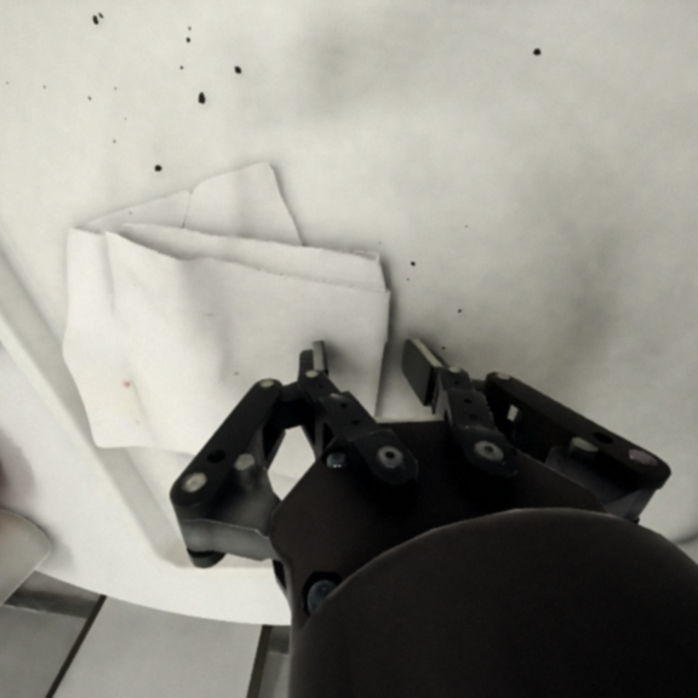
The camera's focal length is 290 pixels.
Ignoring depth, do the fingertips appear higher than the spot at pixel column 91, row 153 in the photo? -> no
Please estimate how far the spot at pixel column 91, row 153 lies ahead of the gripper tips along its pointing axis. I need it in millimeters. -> 41 mm
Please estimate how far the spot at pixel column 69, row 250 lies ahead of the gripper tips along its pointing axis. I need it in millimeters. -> 32 mm
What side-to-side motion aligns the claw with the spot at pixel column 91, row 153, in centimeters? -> left 14.3 cm
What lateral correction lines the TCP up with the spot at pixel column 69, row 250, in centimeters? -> left 16.5 cm
